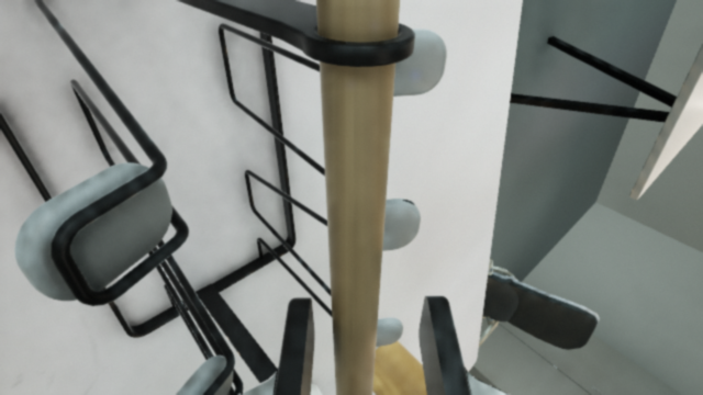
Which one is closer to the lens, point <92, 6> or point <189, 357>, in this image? point <92, 6>
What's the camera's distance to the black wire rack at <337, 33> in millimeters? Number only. 59
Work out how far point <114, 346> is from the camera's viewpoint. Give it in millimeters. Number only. 284
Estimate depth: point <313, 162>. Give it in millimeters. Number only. 195
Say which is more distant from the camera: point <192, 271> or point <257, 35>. point <192, 271>
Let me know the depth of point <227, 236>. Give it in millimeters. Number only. 303
